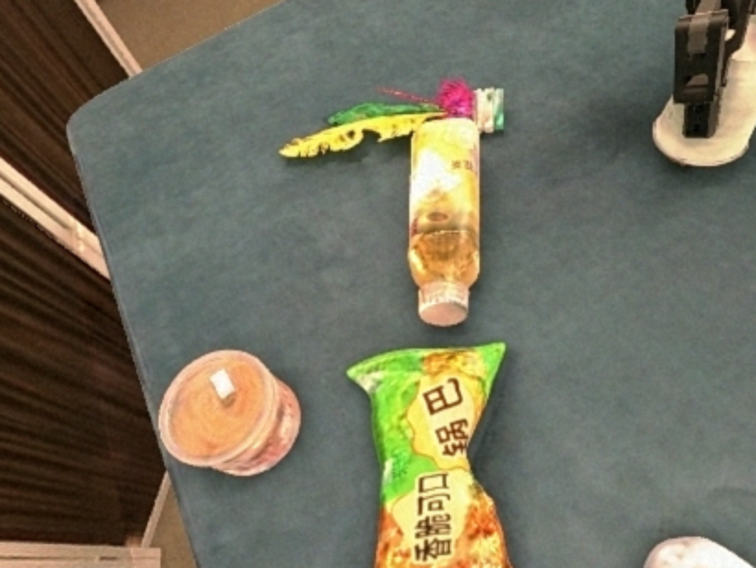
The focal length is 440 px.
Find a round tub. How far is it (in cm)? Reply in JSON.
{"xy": [288, 426], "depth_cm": 33.6}
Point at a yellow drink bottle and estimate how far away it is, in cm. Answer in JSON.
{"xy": [441, 190], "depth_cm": 35.6}
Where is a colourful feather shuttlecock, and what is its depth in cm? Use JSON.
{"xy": [375, 117], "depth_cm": 48.6}
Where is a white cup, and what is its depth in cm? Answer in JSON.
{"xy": [731, 135], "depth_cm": 34.3}
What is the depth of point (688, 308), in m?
0.339
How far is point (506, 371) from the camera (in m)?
0.342
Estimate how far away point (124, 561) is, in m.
0.943
